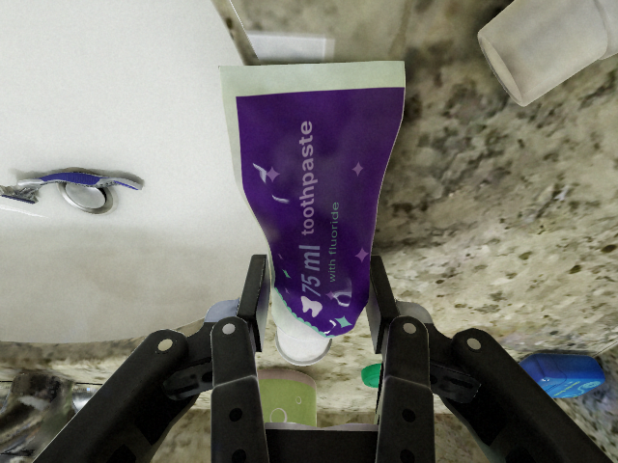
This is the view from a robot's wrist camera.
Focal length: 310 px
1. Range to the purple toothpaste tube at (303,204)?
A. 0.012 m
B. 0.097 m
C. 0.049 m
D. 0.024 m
B
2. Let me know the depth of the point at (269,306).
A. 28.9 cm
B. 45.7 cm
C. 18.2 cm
C
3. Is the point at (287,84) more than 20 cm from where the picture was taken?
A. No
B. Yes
A
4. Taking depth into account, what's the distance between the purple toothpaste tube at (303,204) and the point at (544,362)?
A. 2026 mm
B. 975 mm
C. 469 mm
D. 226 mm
D
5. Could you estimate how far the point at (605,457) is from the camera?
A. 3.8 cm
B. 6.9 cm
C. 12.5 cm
B
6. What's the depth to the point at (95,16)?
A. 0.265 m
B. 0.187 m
B
